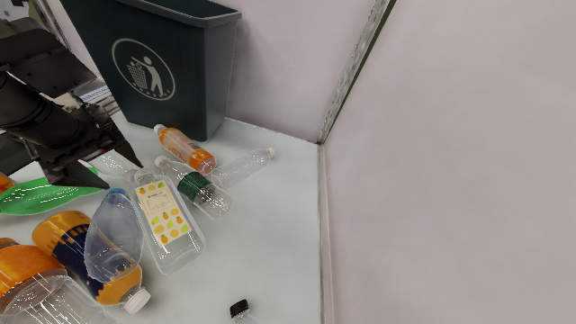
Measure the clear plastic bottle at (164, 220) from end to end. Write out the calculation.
Physical size ≈ 22.0 cm
Edges: (141, 173), (186, 263)
Apparent size = √((186 − 141)² + (263 − 173)²) = 101 px
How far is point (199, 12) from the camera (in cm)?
54.6
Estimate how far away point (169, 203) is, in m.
0.35
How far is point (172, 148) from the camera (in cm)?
49.3
